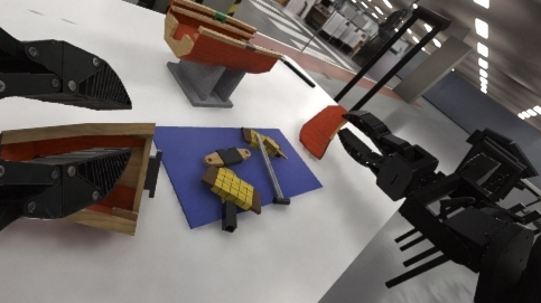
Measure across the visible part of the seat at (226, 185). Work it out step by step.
Actual size ≈ 7.3 cm
Edges: (204, 172), (260, 205)
Size in pixels = √((260 - 204)² + (205 - 172)²) = 65 px
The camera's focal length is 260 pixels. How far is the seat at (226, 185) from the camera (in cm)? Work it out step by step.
Distance = focal length · actual size / size in pixels = 260 · 7.3 / 65 = 29.2 cm
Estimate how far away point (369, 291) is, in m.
1.44
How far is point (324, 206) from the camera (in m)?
0.39
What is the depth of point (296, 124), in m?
0.56
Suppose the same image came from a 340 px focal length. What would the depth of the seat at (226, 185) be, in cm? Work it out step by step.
Distance = focal length · actual size / size in pixels = 340 · 7.3 / 65 = 38.2 cm
